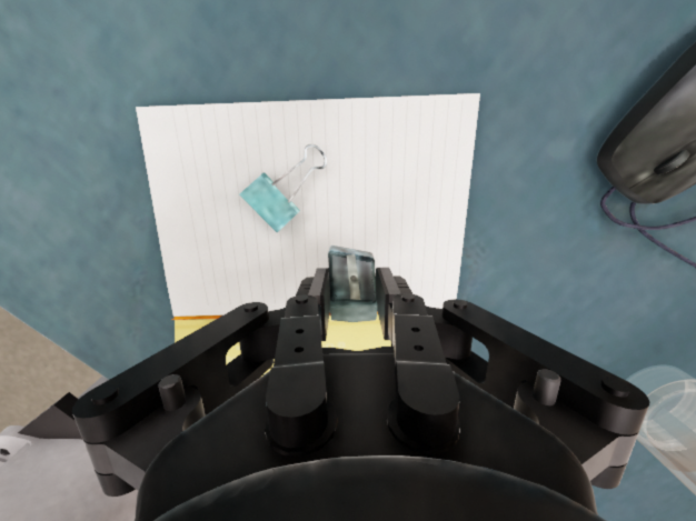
The distance from the camera to the point at (410, 122) is 18 cm.
In the comparison between the small pencil sharpener at (357, 266) and the binder clip at (272, 206), the closer to the camera is the small pencil sharpener.
The depth of the computer mouse cord at (635, 222) is 20 cm.
